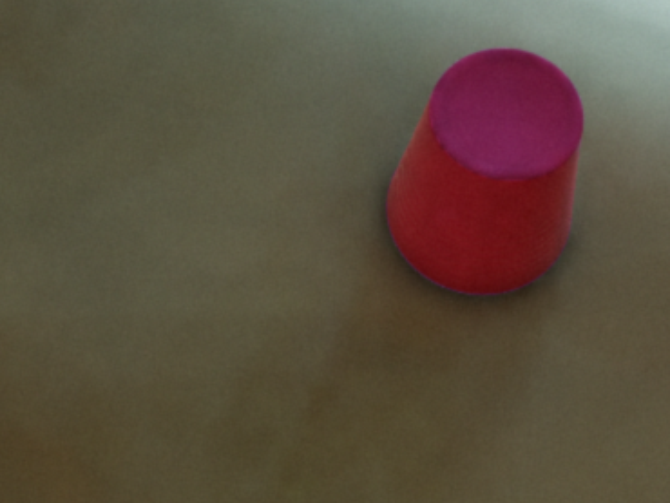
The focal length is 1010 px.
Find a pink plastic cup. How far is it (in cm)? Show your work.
Location: (511, 227)
Edge pixels: (413, 134), (572, 208)
Apparent size = √((572 − 413)² + (208 − 134)²) = 175 px
True size ≈ 6.7 cm
Depth = focal length × true size ÷ apparent size = 1010 × 6.7 ÷ 175 = 38.7 cm
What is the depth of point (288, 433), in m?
0.390
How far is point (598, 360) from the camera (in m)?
0.394
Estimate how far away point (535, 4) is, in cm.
45.6
